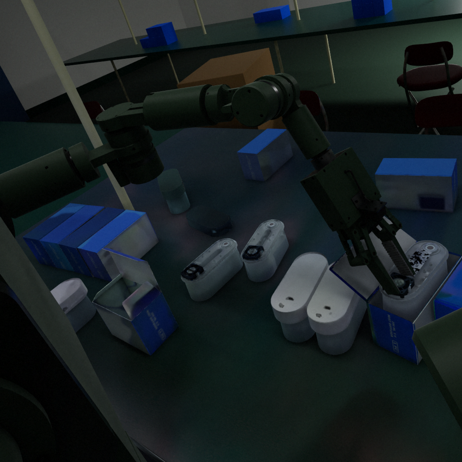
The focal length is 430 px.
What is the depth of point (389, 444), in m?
0.610
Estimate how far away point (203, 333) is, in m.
0.880
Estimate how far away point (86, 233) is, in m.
1.156
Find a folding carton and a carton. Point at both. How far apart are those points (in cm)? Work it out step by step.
Folding carton: pixel (422, 182), depth ≈ 100.6 cm
Carton: pixel (125, 296), depth ≈ 96.2 cm
Difference in the image plane ≈ 72.6 cm
Depth difference = 100.6 - 96.2 = 4.4 cm
Total distance = sqrt(difference in the image plane^2 + depth difference^2) = sqrt(72.6^2 + 4.4^2) = 72.7 cm
